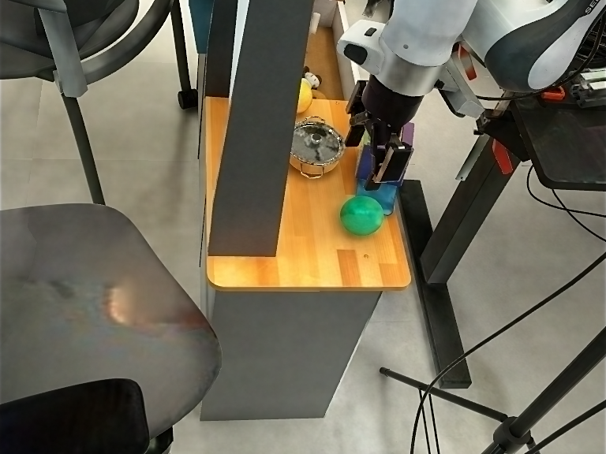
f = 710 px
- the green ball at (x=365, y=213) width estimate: 6.3 cm
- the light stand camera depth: 108.3 cm
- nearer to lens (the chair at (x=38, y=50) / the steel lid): the steel lid
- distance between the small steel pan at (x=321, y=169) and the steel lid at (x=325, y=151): 2.9 cm
